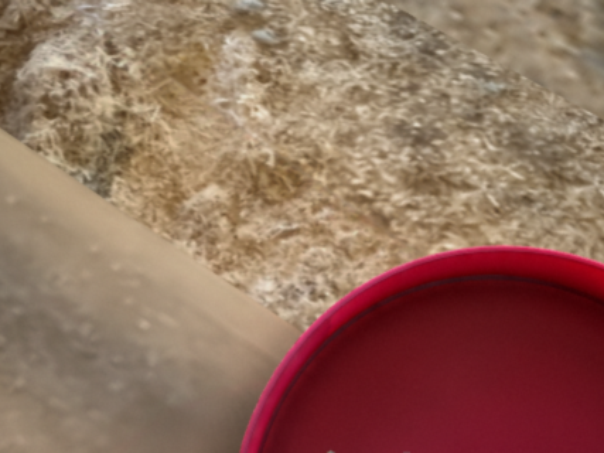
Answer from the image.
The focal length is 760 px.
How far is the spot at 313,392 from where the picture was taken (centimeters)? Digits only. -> 17.7
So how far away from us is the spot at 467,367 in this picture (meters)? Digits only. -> 0.178
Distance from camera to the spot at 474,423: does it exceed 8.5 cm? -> Yes.
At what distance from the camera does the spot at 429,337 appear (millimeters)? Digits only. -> 181
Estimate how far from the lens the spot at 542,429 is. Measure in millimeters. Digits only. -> 171
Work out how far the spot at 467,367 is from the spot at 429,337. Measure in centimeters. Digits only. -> 1.1
